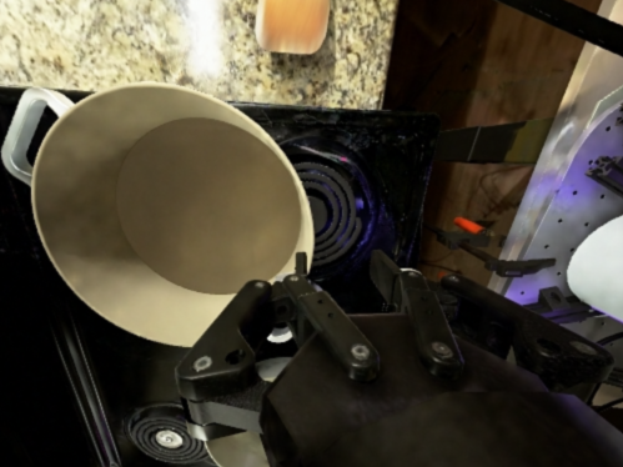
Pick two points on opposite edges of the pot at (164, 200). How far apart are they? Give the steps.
Actual size ≈ 23.1 cm
Edge pixels: (48, 255), (258, 124)
Apparent size = √((258 - 48)² + (255 - 124)²) = 248 px
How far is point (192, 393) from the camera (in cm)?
6.8
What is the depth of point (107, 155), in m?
0.239
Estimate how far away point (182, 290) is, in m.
0.312
